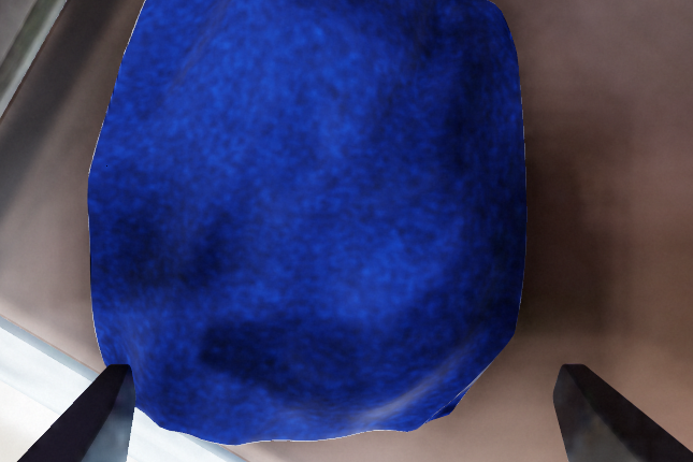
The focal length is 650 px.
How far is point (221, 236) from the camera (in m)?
0.142
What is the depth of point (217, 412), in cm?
15.3
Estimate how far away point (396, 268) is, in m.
0.136
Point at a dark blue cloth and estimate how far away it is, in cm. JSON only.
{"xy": [234, 263], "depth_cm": 14.3}
